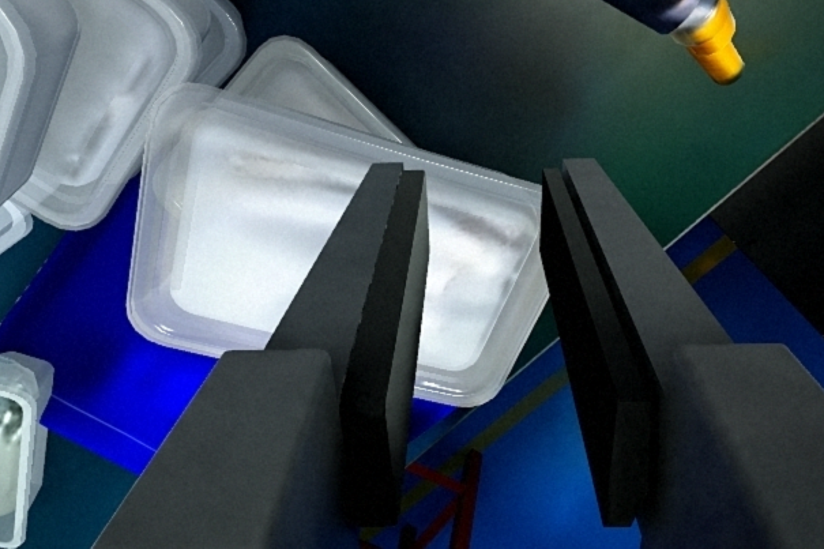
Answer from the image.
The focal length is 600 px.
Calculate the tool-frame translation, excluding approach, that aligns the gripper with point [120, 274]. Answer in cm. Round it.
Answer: left 23 / down 17
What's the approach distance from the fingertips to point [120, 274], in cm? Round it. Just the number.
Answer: 27
